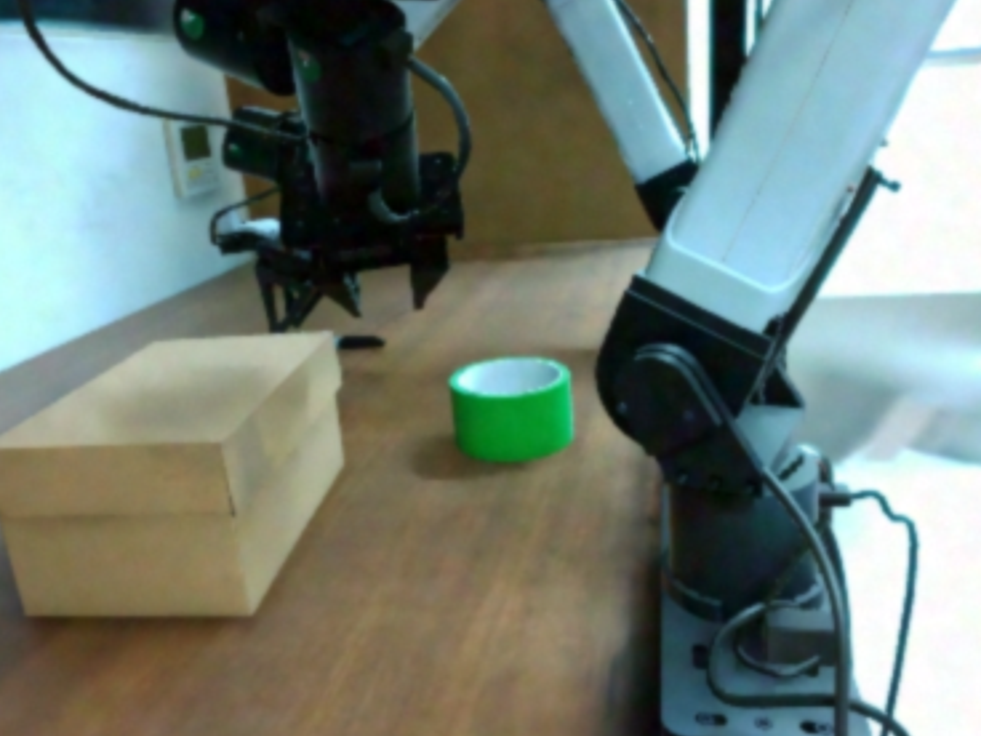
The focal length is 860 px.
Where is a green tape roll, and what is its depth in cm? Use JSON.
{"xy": [499, 404], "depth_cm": 59.9}
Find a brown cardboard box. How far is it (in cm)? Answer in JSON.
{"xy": [115, 500], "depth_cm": 44.1}
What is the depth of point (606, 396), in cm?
36.0
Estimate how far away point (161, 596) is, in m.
0.455
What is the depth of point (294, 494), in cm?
52.8
